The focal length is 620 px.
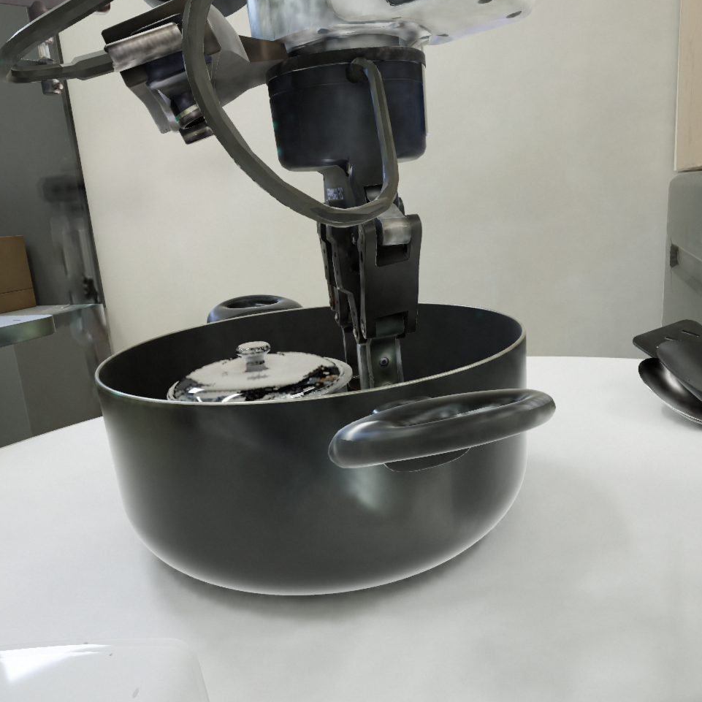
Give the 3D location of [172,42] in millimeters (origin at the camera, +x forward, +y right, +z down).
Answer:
(213, -61, -106)

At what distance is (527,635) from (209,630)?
5.52 inches

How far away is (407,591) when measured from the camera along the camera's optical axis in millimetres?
295

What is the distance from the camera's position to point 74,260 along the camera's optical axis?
1951 mm

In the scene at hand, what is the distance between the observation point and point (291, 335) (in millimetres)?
489

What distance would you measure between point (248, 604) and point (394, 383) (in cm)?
12.8

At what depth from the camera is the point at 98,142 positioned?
1828 mm

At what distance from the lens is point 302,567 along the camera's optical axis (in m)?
0.271

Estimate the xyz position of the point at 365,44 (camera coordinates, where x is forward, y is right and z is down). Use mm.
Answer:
(275, 7, -136)

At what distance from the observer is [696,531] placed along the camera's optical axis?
322mm

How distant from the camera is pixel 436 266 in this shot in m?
1.534

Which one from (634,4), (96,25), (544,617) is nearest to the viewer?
(544,617)

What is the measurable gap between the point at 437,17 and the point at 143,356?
0.888 ft

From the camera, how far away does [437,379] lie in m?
0.265

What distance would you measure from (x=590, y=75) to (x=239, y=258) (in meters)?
0.983

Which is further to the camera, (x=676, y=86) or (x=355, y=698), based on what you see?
(x=676, y=86)

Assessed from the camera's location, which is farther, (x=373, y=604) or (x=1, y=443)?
(x=1, y=443)
